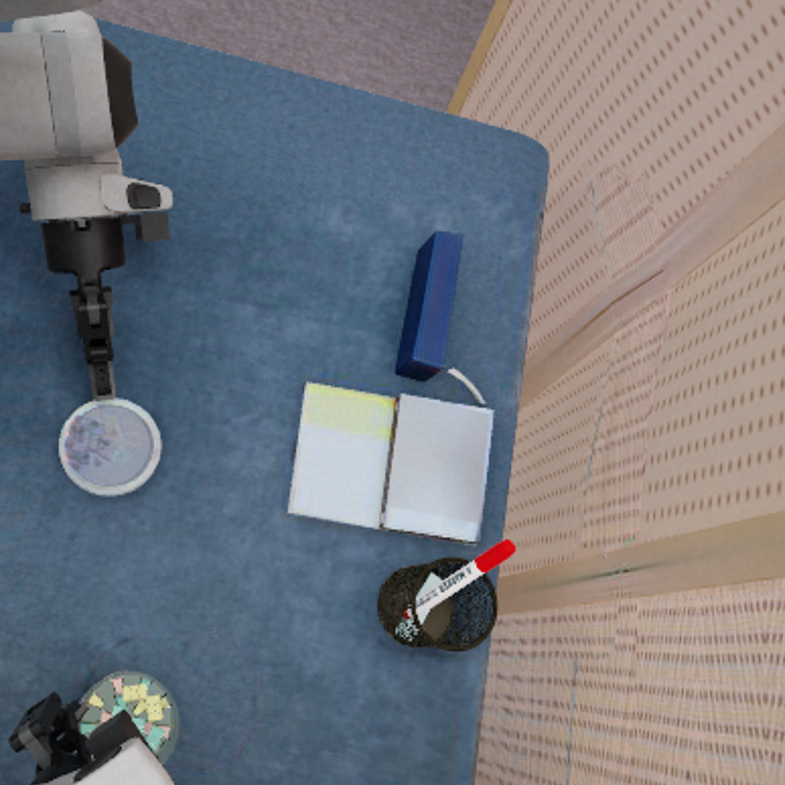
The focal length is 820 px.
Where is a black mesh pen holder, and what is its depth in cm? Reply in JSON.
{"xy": [392, 593], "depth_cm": 85.5}
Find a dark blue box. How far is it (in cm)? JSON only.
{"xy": [431, 339], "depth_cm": 88.5}
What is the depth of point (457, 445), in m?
0.89
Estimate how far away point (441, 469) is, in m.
0.88
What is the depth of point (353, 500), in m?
0.87
